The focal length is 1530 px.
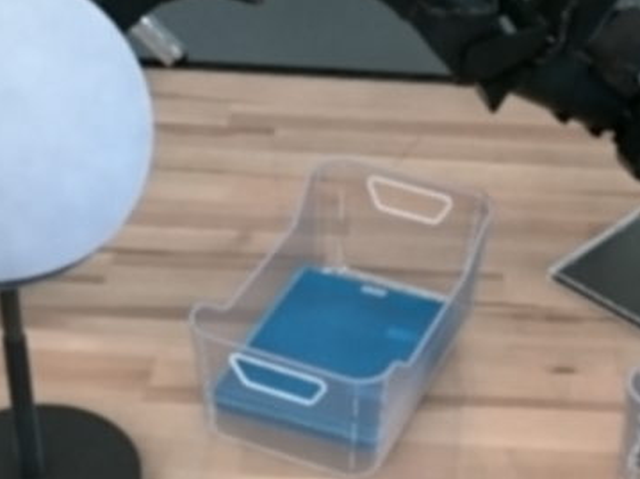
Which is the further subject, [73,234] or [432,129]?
[432,129]

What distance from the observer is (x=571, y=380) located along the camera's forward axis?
4.017 ft

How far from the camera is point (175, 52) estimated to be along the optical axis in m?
1.60

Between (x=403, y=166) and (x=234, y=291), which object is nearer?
(x=234, y=291)

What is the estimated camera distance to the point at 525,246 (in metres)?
1.37

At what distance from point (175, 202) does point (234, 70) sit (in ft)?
0.80

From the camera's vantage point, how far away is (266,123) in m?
1.53

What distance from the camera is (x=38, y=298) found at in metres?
1.29

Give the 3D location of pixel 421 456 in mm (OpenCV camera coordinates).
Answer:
(77, 164, 1148)

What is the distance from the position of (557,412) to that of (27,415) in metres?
0.41

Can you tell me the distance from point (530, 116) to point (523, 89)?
256 millimetres

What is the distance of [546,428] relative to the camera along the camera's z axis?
3.862ft

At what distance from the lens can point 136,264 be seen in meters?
1.34

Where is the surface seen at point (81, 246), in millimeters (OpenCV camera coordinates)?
(-138, 4, 897)

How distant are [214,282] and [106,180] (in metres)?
0.45

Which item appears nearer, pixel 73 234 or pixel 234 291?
pixel 73 234

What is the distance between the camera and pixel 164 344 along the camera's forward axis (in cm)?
124.9

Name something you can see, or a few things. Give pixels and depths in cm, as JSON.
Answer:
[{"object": "clear plastic bin", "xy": [373, 235], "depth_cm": 130.7}]
